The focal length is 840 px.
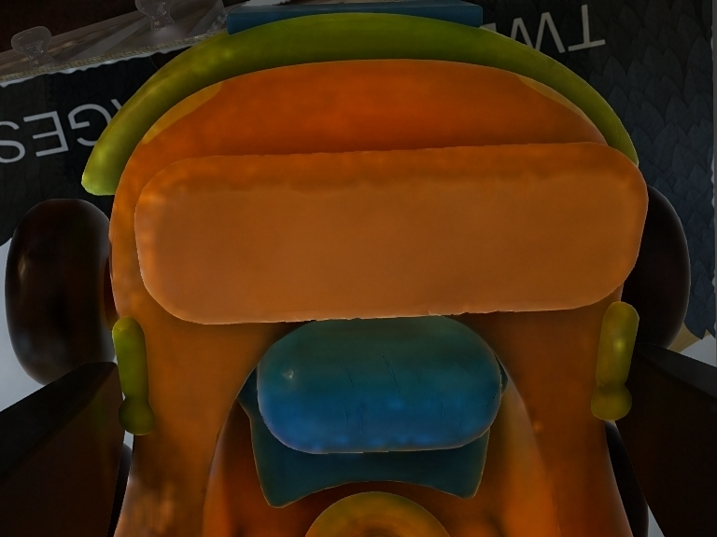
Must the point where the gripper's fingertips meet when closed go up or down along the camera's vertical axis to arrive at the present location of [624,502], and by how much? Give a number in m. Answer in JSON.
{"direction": "down", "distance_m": 0.020}

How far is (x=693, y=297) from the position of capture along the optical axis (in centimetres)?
18.2

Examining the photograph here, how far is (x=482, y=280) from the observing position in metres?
0.080

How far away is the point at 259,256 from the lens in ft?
0.252

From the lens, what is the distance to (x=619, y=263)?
80 millimetres

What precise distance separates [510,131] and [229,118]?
3.0 cm

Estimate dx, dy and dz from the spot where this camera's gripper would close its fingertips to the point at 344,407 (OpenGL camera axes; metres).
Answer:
(-0.001, 0.002, 0.024)

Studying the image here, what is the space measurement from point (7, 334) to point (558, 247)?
0.133 m

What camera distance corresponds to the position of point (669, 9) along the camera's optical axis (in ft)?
0.523

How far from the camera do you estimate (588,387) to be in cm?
10.3

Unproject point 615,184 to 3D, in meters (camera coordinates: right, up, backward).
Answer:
(0.023, 0.008, -0.076)

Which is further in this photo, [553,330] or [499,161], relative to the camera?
[553,330]

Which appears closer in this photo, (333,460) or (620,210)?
(620,210)

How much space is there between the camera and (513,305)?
0.082 meters

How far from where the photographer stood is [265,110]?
3.50 inches

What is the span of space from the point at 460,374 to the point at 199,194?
0.116ft

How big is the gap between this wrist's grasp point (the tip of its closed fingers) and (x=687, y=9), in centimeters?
10.1

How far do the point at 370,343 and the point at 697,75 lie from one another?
10.6 cm

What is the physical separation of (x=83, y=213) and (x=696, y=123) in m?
0.118

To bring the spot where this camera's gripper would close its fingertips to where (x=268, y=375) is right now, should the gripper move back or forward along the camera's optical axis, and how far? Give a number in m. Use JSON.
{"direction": "back", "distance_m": 0.022}

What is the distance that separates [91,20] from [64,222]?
116.8 centimetres

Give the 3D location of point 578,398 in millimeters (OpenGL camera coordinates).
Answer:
(26, -16, -102)

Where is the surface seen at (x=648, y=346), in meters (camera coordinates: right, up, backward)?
(0.037, -0.010, -0.110)

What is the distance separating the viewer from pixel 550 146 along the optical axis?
76 millimetres

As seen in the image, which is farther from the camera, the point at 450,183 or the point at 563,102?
the point at 563,102
